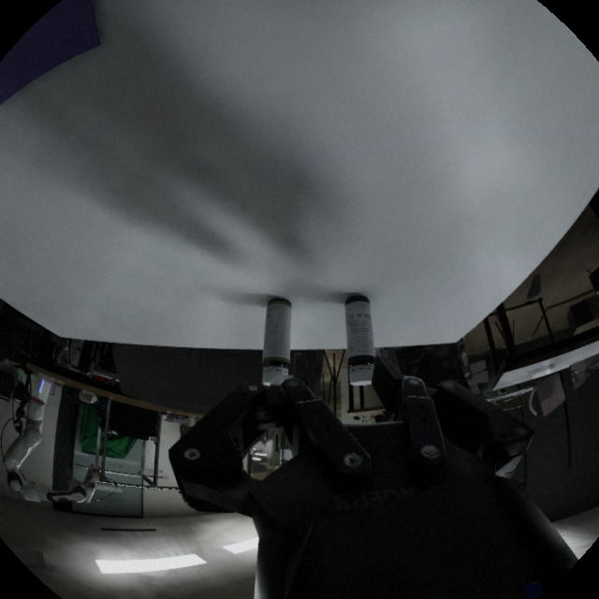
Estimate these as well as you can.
Between point (507,453) and the white cylinder @ (273,346), how much farther out is the latter? [cm] Digits only. Answer: 15.1
distance camera the white bottle @ (365,353)
[cm] Digits only. Answer: 20.6
Please report the distance between the lens and point (391,482). [cm] Digits only. Answer: 6.1
